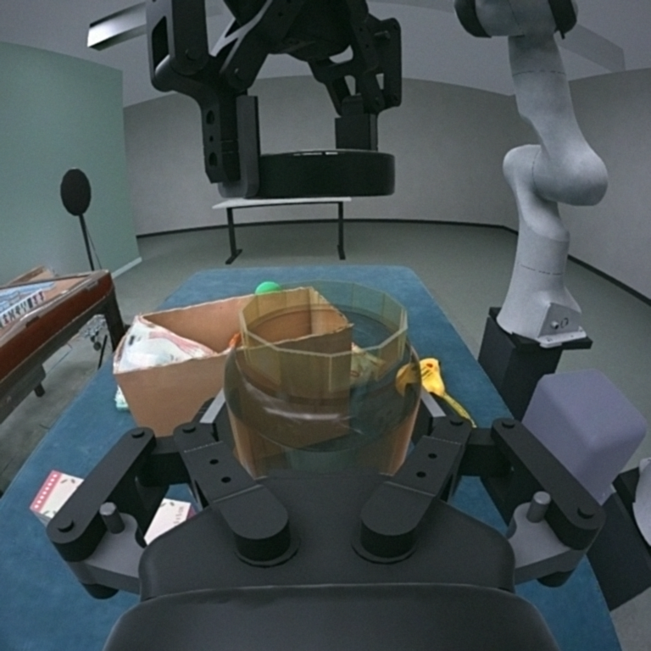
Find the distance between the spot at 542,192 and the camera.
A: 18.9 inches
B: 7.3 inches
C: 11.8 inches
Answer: A
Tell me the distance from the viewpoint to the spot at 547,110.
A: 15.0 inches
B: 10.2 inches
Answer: A
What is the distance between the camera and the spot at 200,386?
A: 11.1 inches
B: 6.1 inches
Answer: A
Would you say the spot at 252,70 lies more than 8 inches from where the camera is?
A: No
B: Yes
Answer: A
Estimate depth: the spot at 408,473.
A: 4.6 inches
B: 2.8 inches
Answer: B
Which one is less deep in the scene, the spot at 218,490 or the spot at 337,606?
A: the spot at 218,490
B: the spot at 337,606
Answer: B
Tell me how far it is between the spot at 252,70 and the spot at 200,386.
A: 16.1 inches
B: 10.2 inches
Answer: B
